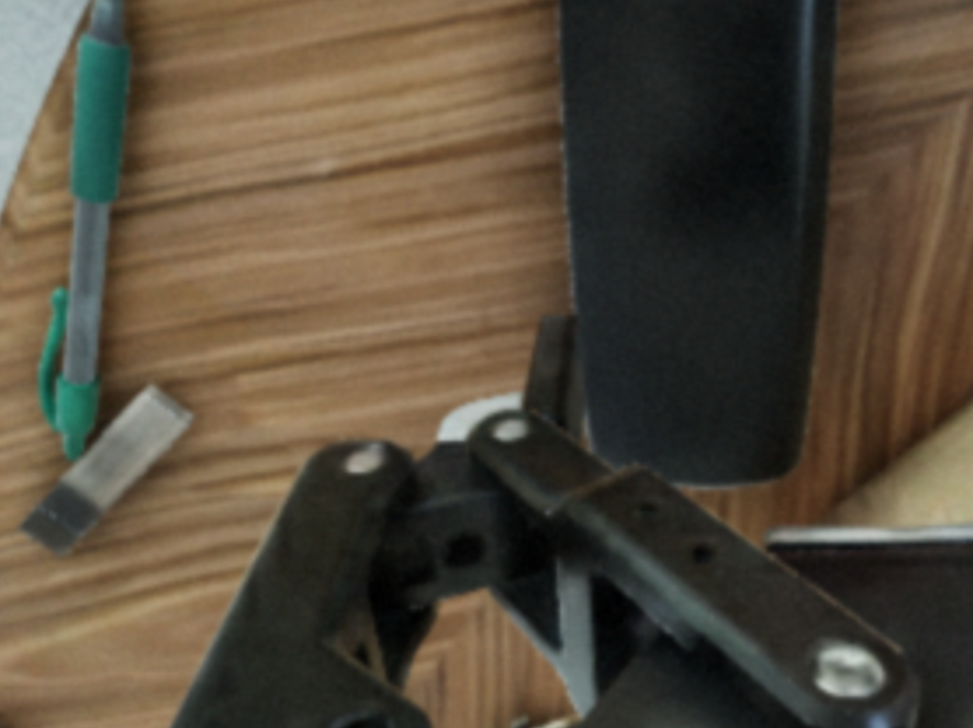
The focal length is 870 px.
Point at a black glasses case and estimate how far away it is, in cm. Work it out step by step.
Pixel: (663, 15)
Edge pixels: (564, 159), (832, 159)
Apparent span = 832 − 564 = 268 px
Physical span ≈ 6.2 cm
Distance = focal length × physical span / apparent span = 870 × 6.2 / 268 = 20.1 cm
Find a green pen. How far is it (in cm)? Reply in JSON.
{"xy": [85, 176], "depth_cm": 22.0}
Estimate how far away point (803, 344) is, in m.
0.22
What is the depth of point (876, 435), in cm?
26.8
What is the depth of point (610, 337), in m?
0.22
